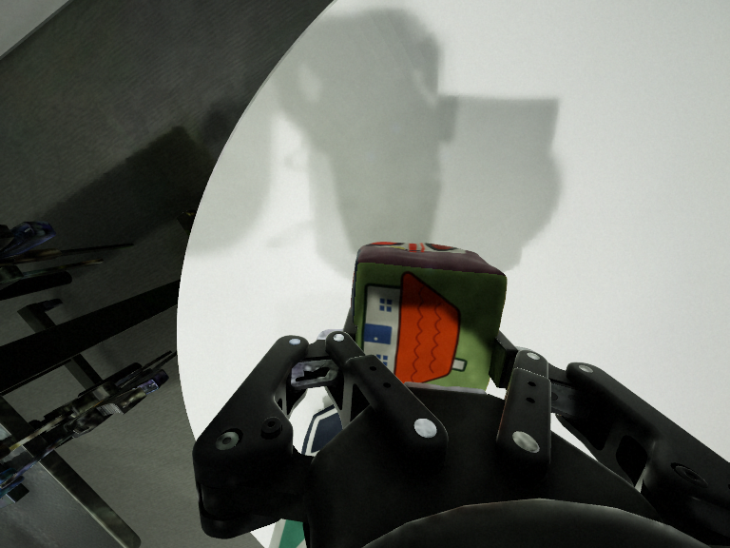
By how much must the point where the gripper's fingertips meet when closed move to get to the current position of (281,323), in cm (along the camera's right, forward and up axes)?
(-12.7, 12.0, -2.6)

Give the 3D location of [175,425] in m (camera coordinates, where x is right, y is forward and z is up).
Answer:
(-0.954, 1.278, -0.763)

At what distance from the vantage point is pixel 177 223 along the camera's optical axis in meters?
1.007

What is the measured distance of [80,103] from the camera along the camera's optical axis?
905 mm

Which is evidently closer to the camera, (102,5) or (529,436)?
(529,436)

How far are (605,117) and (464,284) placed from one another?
242 mm

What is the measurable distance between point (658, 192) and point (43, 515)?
77.8cm

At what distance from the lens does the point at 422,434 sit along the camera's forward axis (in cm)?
6.4

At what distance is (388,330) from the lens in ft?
0.426

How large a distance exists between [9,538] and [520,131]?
0.772 m

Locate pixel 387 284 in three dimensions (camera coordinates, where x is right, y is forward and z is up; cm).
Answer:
(1.1, 12.3, -0.5)

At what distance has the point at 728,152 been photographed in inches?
9.05

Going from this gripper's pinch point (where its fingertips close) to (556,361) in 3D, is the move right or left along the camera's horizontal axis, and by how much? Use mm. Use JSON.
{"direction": "right", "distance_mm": 185}

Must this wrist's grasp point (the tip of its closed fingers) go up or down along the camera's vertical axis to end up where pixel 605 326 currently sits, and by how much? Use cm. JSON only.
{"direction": "down", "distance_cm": 2.8}

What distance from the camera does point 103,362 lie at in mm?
1192

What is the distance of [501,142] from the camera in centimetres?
23.3

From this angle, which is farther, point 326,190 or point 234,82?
point 234,82

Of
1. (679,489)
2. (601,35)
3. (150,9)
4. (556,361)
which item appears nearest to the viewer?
(679,489)

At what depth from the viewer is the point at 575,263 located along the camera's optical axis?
0.260 meters

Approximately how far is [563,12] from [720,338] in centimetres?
36.8

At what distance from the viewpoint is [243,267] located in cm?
27.1

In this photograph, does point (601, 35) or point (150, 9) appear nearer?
point (601, 35)

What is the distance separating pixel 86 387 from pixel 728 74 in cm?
185.1

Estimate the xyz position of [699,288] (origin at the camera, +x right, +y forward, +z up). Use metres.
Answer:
(0.346, 0.263, -0.015)

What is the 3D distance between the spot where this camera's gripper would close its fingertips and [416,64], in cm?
21.7

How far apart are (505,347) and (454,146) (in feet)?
0.625

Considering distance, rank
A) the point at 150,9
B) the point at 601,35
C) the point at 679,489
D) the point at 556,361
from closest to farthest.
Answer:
the point at 679,489 → the point at 601,35 → the point at 556,361 → the point at 150,9
